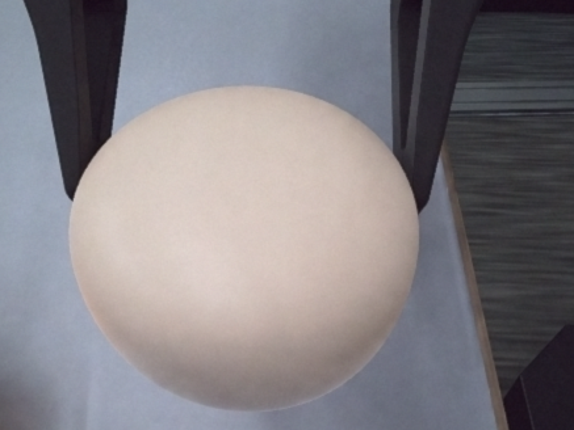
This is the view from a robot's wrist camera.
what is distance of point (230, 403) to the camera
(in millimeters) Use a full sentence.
The distance between the lens and point (230, 403) is 123 mm.

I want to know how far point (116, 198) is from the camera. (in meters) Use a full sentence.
Point (116, 198) is at a depth of 0.121 m.

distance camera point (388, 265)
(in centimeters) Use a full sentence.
Relative to the camera, point (388, 265) sits at a depth of 12.0 cm.

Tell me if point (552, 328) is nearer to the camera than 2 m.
Yep

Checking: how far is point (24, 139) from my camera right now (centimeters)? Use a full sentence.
The estimated depth of point (24, 139) from the camera is 39.0 cm.

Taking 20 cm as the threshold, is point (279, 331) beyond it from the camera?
Nope

